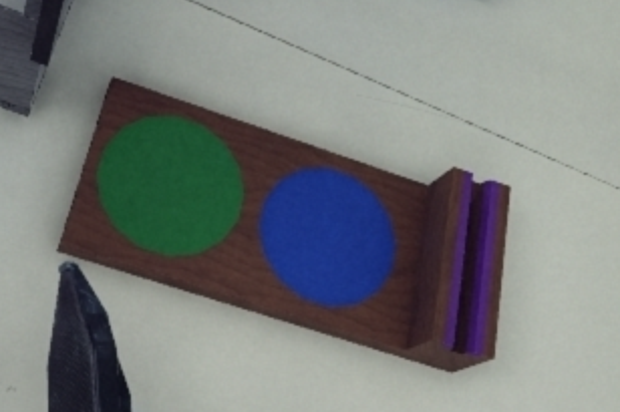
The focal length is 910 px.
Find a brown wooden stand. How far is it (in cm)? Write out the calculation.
Pixel: (172, 208)
Opposite edges: (86, 157), (501, 284)
Apparent size = √((501 − 86)² + (284 − 157)²) = 434 px
Physical size ≈ 19.1 cm
Depth = focal length × physical size ÷ apparent size = 910 × 19.1 ÷ 434 = 40.0 cm
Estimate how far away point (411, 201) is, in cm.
43.4
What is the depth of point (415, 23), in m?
0.49
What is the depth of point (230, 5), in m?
0.46
